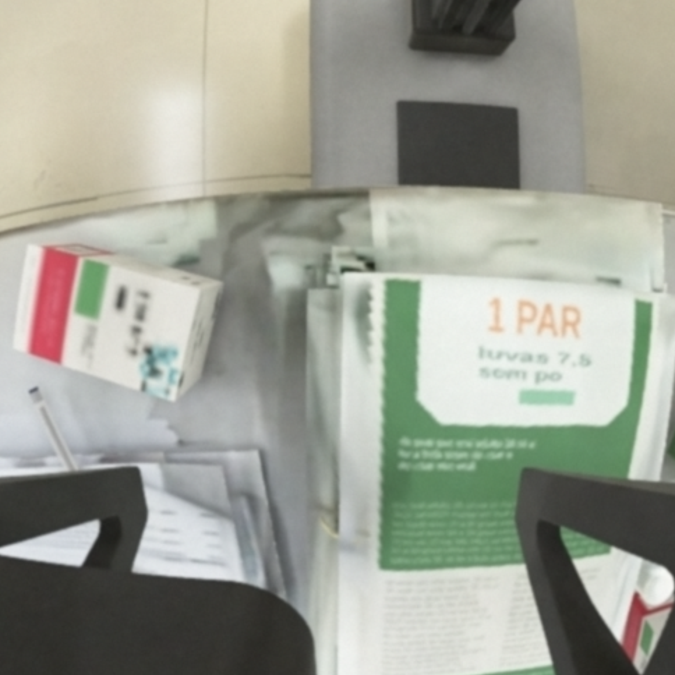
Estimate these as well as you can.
> Distance of the surface at 151,198 from the lens?
(1) 559 millimetres
(2) 985 millimetres
(3) 1738 millimetres
(4) 3064 millimetres
2
> depth of the surface at 374,292
(1) 110 millimetres
(2) 155 millimetres
(3) 218 millimetres
(4) 78 millimetres
2
> Which lies at a shorter distance from the camera: the surface at 476,322 or the surface at 131,158?
(1) the surface at 476,322
(2) the surface at 131,158
1
> What is the depth value of the surface at 555,67?
(1) 732 millimetres
(2) 1385 millimetres
1
> Can you tell if the surface at 350,106 is more than 2000 millimetres away from the camera?
(1) No
(2) Yes
1
> Calculate the distance from the surface at 131,158 to the surface at 282,165.
(1) 957 millimetres
(2) 324 millimetres
(3) 188 millimetres
(4) 557 millimetres
2
